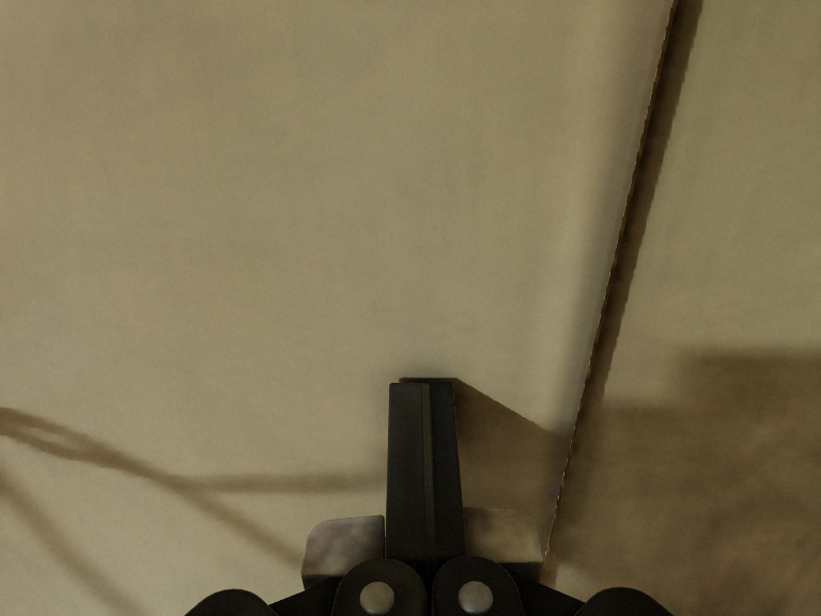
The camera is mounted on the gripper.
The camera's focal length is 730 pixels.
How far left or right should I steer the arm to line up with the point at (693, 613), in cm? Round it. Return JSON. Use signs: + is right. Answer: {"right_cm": 8}
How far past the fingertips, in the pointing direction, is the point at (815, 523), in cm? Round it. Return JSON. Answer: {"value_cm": 1}
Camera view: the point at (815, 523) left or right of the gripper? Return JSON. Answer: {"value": "right"}
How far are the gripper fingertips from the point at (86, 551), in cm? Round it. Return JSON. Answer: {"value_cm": 10}
